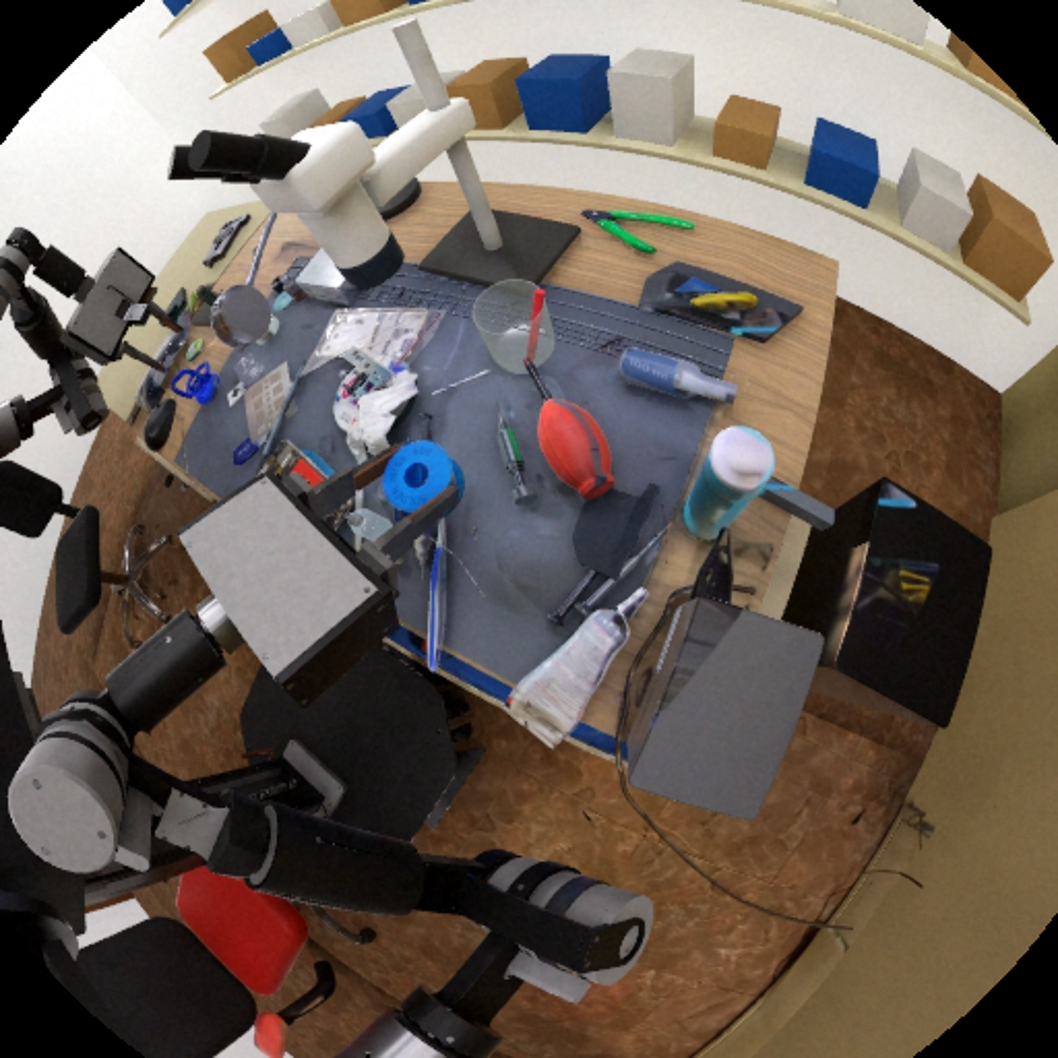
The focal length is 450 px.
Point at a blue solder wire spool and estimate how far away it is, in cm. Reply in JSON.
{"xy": [420, 463], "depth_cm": 32.8}
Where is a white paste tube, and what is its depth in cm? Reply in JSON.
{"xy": [585, 660], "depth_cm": 35.3}
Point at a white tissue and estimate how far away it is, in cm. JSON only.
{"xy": [372, 437], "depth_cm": 43.4}
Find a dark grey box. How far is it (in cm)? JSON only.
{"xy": [742, 666], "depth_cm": 24.5}
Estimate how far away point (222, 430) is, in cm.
55.2
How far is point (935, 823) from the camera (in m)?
0.607
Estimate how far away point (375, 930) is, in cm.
98.3
